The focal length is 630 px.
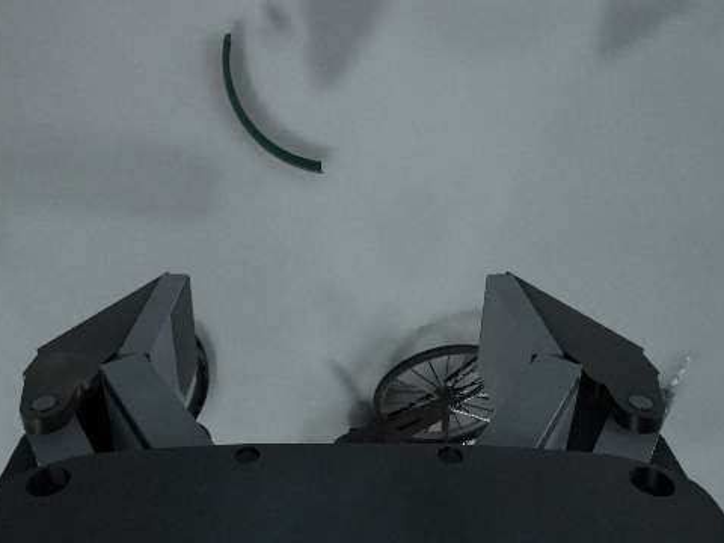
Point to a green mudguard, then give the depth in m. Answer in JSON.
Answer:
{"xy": [245, 122], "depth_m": 0.195}

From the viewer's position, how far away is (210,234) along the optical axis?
0.23 metres

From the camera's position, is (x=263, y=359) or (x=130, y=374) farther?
(x=263, y=359)

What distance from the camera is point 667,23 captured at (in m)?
0.21

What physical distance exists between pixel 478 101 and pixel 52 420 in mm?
166

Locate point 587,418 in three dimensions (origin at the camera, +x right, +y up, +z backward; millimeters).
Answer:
(43, -28, -123)

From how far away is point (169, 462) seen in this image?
73 mm

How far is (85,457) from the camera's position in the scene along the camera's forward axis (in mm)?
73

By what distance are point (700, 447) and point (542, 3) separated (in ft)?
0.94

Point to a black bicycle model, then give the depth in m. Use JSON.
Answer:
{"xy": [386, 429], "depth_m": 0.286}

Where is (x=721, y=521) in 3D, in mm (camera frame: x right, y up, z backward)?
(38, -26, -68)

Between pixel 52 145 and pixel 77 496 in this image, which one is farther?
pixel 52 145

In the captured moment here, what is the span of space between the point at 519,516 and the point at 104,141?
0.18m

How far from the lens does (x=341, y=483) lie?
7.1 centimetres

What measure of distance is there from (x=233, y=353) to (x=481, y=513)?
0.690 ft

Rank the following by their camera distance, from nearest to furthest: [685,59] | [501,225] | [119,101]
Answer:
1. [119,101]
2. [685,59]
3. [501,225]

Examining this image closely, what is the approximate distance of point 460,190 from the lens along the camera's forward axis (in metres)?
0.23

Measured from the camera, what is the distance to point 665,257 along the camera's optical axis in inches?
10.77

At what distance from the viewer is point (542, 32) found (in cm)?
20.3
